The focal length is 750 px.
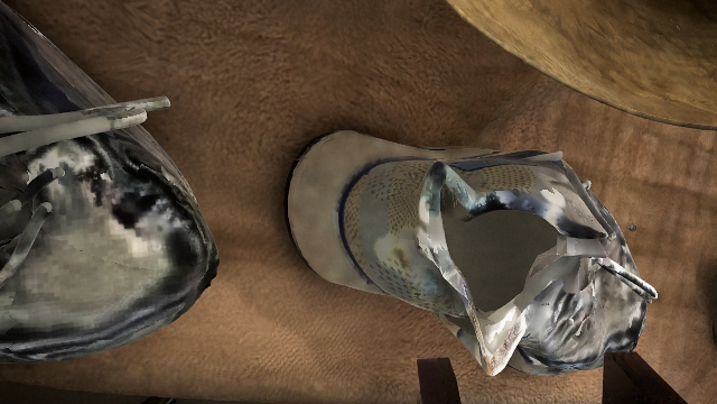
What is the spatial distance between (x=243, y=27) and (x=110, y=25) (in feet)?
0.201

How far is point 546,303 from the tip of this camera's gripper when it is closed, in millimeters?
211

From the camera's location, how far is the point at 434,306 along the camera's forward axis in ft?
1.098

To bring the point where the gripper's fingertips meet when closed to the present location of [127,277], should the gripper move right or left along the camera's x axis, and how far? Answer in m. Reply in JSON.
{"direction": "left", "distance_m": 0.121}

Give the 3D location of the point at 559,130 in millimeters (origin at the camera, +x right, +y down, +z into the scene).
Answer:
(128, -45, 476)

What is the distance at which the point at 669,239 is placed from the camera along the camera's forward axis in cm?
55.8

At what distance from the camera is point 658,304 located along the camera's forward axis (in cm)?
56.2

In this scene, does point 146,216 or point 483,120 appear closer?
point 146,216

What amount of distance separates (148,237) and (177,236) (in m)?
0.011

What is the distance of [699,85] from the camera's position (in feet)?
0.832

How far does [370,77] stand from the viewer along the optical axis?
1.256 ft

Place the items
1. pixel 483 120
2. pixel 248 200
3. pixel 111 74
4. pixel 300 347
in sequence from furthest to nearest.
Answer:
1. pixel 483 120
2. pixel 300 347
3. pixel 248 200
4. pixel 111 74

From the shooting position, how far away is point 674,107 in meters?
0.237

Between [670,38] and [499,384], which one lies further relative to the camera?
[499,384]

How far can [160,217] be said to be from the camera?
0.280m

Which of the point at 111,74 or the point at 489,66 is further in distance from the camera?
the point at 489,66

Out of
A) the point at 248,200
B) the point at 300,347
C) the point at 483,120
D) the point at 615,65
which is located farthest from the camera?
the point at 483,120

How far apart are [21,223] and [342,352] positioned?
200mm

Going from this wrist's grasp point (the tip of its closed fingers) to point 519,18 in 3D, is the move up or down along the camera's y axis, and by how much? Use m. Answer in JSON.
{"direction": "up", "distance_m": 0.098}

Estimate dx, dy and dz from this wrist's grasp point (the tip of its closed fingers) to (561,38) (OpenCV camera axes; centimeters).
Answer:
(2.8, -9.4, 7.2)

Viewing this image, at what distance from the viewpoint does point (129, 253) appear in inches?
10.78

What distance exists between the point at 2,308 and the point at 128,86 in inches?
4.38

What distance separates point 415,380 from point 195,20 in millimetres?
241

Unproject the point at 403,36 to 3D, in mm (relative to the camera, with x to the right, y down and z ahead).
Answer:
(24, -88, 399)

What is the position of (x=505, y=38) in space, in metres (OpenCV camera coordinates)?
(0.042, -0.046, 0.211)

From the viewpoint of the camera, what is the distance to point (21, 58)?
0.861 feet

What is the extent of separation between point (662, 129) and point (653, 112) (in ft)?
1.092
